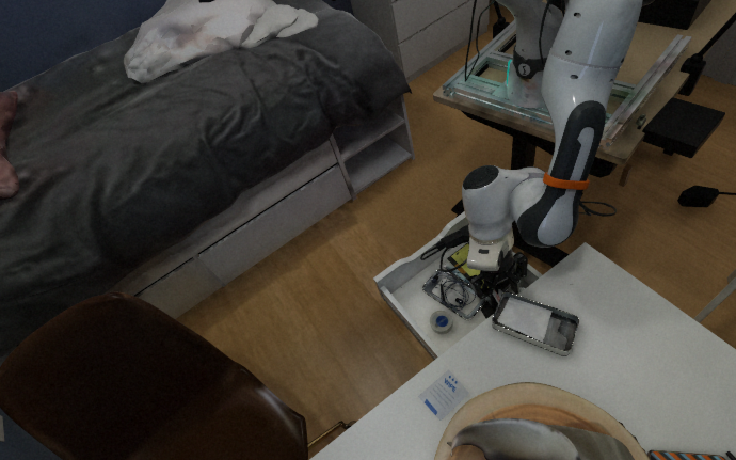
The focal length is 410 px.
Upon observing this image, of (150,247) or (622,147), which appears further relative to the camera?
(150,247)

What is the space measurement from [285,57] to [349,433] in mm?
1400

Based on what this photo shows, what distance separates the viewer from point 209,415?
1.168 m

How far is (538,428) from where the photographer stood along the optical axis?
1.895 feet

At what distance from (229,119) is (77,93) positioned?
77.6cm

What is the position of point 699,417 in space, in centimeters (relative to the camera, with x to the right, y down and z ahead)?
(54.9, 31.0, 65.3)

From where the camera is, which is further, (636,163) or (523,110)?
(636,163)

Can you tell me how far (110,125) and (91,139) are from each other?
0.271ft

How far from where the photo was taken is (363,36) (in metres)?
1.725

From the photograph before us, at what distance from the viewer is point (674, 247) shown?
1.607 m

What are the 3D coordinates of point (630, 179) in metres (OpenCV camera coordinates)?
(1.224, -0.233, 1.847)

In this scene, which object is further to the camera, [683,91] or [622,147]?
[683,91]

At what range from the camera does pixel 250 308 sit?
6.266 ft

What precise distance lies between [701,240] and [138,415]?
207.2 cm

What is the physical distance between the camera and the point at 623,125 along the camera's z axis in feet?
3.362

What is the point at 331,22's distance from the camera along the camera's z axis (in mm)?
1735

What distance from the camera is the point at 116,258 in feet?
5.064
